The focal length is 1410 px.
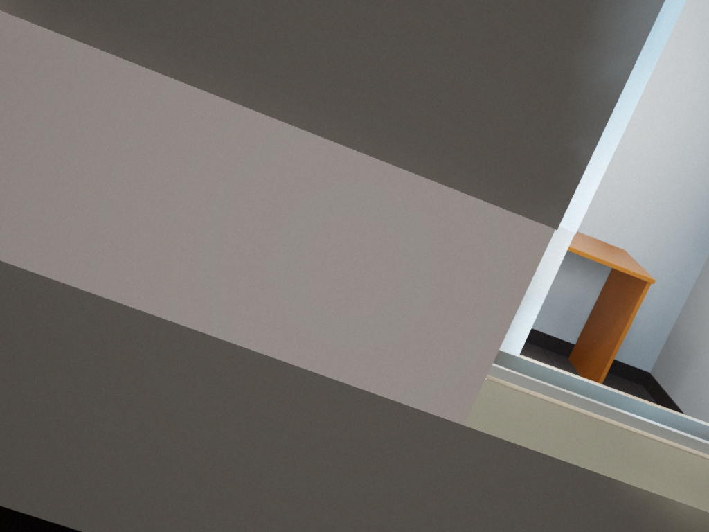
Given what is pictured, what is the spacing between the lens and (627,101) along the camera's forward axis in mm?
4036

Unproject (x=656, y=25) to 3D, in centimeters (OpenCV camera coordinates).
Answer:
(85.1, -67.5, 398.0)

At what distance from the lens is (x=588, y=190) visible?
410.3 centimetres

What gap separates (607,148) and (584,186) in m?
0.127

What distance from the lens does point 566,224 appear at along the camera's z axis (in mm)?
4126

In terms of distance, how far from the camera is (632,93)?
4.031 meters

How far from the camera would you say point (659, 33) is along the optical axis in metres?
3.988

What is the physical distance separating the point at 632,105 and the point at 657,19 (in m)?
0.252

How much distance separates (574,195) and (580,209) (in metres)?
0.047

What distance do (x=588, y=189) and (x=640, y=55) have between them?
0.409m

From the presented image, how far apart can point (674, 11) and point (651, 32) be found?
8.6cm

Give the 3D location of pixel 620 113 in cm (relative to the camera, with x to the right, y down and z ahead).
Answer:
(76.1, -43.5, 404.5)

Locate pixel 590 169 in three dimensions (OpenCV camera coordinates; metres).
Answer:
(0.683, -0.279, 4.085)

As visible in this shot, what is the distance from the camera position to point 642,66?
13.159 ft

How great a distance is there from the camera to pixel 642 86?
158.60 inches

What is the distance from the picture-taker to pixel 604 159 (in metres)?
4.080

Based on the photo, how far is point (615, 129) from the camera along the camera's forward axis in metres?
4.057

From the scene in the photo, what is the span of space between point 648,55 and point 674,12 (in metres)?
0.137
